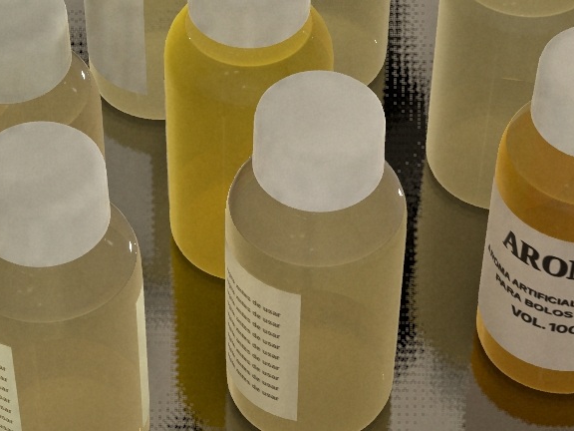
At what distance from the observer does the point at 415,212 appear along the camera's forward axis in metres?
0.584

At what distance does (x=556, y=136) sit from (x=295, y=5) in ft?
0.231

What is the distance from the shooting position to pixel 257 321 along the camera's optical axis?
0.499 metres

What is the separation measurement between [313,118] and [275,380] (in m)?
0.075

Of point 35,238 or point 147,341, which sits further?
point 147,341

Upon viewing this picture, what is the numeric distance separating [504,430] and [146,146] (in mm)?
136

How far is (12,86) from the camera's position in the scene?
1.609 feet

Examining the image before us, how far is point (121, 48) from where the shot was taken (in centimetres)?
58.5

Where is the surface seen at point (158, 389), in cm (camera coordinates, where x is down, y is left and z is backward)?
(4.4, 3.3, -54.1)

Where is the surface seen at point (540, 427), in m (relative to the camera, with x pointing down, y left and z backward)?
(0.053, -0.064, -0.535)

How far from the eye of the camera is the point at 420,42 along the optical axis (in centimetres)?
62.9

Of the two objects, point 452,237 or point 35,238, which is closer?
point 35,238

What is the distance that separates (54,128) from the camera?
466 millimetres

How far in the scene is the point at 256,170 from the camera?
1.568ft

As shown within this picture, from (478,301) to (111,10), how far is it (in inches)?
5.04

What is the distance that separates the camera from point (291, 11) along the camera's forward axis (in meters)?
0.505

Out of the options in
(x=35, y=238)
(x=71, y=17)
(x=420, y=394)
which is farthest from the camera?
(x=71, y=17)

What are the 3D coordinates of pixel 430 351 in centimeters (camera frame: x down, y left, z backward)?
(3.5, -3.7, -55.1)

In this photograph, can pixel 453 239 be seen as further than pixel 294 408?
Yes

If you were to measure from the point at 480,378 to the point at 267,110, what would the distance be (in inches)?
4.45

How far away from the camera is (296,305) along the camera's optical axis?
1.601 ft

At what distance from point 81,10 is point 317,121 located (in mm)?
186

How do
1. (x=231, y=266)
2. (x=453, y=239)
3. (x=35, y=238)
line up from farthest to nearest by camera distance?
(x=453, y=239) → (x=231, y=266) → (x=35, y=238)
